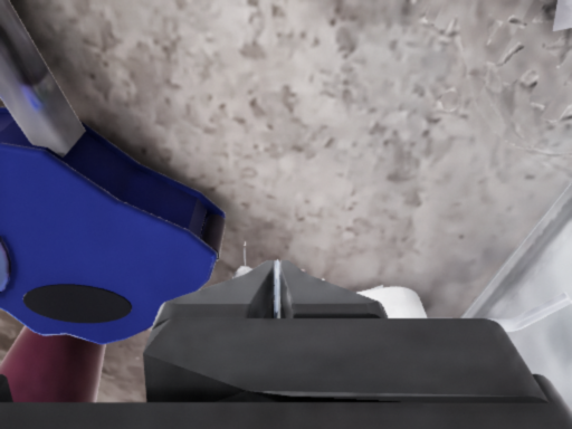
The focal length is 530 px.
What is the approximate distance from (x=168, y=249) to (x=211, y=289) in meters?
0.149

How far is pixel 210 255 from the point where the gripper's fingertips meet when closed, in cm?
9.1

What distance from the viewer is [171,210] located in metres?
0.275

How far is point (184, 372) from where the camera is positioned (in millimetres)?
96

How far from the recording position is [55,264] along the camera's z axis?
0.275 metres

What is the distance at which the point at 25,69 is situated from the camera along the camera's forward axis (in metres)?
0.233

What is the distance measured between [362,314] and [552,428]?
0.125 ft

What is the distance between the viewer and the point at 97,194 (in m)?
0.251

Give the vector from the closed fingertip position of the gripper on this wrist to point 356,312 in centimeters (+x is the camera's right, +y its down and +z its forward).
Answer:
(1.7, -0.2, -8.0)

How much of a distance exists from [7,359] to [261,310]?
27.5cm

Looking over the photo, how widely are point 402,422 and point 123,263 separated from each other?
0.713 feet

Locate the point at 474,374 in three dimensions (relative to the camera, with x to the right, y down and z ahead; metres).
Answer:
(0.032, 0.027, 0.091)

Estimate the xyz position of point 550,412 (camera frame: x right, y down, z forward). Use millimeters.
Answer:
(41, 31, 84)

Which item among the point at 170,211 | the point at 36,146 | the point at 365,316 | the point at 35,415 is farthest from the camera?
the point at 170,211

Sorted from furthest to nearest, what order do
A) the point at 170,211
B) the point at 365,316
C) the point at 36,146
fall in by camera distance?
the point at 170,211 > the point at 36,146 > the point at 365,316

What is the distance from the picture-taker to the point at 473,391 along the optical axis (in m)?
0.087

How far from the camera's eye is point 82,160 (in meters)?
0.260

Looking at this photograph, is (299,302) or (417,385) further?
(299,302)

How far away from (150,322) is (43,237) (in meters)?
0.074

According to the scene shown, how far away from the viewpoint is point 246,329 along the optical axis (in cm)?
10.3

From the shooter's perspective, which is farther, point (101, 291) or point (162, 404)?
point (101, 291)

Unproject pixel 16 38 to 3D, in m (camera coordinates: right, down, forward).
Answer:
(-0.117, -0.077, 0.232)

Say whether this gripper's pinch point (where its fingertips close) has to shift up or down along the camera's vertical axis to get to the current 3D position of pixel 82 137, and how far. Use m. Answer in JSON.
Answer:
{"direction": "up", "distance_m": 0.061}

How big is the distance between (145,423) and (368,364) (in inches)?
1.55

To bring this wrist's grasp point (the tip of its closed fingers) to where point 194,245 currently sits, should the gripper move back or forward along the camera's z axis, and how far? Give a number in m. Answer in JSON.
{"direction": "forward", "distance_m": 0.080}

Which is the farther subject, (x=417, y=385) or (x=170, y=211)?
(x=170, y=211)

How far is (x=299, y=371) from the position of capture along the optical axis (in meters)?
0.096
